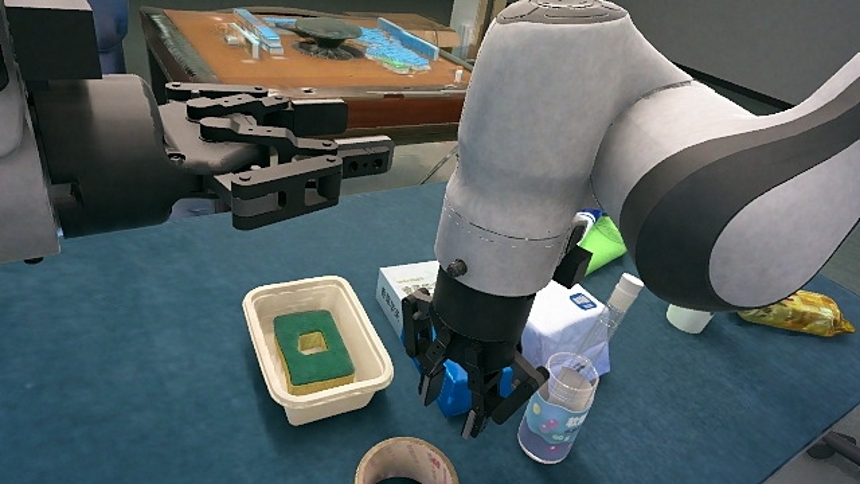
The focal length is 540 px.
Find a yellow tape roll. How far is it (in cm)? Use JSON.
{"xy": [423, 455], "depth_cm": 49.9}
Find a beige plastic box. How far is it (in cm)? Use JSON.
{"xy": [265, 308], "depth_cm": 63.5}
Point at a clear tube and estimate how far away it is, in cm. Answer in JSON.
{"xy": [595, 336], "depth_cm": 50.7}
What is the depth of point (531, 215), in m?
0.326
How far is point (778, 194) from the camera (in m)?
0.234
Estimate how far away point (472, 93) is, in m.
0.315
